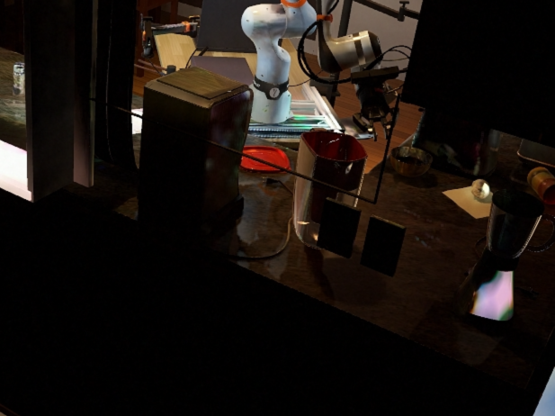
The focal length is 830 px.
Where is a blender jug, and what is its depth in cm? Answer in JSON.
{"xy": [505, 219], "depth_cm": 169.7}
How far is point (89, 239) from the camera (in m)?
2.177
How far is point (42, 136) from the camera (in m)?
1.948
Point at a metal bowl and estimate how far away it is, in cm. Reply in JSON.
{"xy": [419, 165], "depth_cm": 244.2}
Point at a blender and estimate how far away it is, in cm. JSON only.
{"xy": [489, 279], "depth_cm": 178.3}
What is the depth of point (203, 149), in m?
1.881
